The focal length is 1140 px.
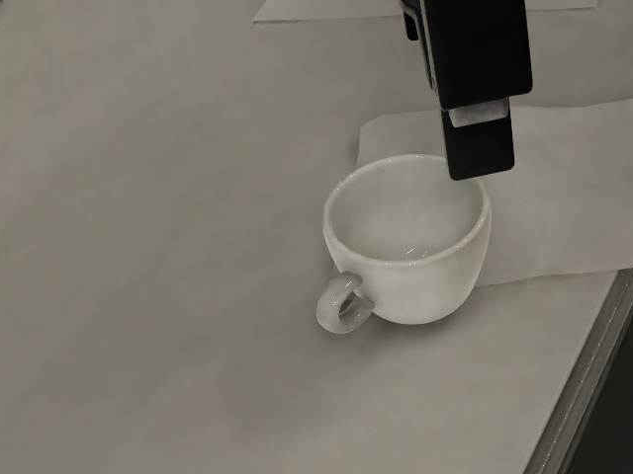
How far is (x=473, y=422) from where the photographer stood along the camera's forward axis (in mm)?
414

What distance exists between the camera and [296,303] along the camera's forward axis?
1.556ft

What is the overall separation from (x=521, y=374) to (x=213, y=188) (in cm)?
18.5

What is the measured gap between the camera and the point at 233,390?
1.458 feet

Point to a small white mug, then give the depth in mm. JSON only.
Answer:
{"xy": [418, 268], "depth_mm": 412}

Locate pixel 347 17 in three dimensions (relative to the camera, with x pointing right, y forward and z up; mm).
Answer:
(17, 632, 121)

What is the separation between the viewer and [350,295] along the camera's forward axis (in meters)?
0.47

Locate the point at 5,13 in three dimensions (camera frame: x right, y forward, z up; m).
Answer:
(-0.191, 0.703, 0.138)

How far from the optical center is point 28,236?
0.54 m

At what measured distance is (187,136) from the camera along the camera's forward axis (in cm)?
57.5

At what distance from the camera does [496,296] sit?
458 mm

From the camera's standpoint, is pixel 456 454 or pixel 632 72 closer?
pixel 456 454

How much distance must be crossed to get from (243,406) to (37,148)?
0.22 metres

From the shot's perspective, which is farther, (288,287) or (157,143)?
(157,143)

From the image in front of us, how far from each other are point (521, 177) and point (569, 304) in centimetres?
7.9

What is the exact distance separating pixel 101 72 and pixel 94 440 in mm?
262

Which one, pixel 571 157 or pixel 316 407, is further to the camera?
pixel 571 157

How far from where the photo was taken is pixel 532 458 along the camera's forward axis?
1.322 ft
